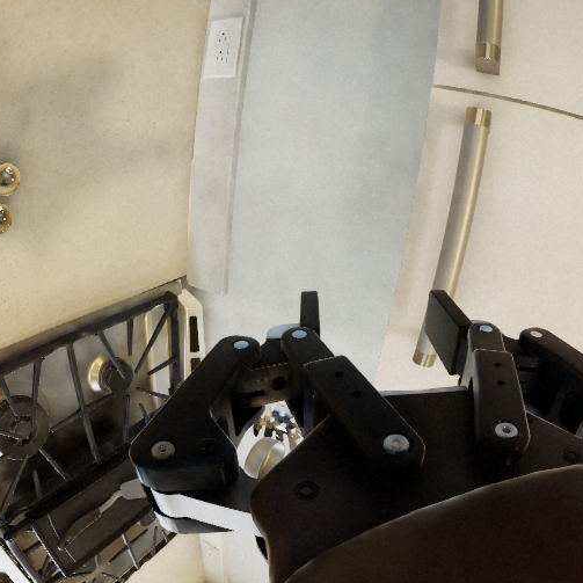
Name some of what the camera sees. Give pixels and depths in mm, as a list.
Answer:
- spatula [131, 486]: 680 mm
- black griddle plate [123, 518]: 699 mm

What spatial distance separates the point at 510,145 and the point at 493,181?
28 mm

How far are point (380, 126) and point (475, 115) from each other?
396 mm

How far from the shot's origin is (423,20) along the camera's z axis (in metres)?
0.458

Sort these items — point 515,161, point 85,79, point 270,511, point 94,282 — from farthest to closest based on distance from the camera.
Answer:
point 94,282, point 85,79, point 515,161, point 270,511

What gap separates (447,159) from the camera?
0.234 meters

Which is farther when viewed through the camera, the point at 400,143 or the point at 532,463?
the point at 400,143

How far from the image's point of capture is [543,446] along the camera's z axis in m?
0.070

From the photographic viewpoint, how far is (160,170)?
0.660m

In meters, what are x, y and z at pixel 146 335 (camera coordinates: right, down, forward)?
(-0.315, 0.096, 0.786)

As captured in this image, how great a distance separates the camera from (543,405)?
0.111 m

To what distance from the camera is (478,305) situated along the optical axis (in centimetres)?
25.0

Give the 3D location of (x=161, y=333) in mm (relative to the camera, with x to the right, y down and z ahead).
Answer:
(-279, 90, 785)

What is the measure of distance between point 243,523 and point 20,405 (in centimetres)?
62.0

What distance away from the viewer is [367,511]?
0.204 feet

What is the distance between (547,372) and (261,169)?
2.086 feet

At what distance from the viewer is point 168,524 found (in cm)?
7.8

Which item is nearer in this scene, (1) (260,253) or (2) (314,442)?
(2) (314,442)
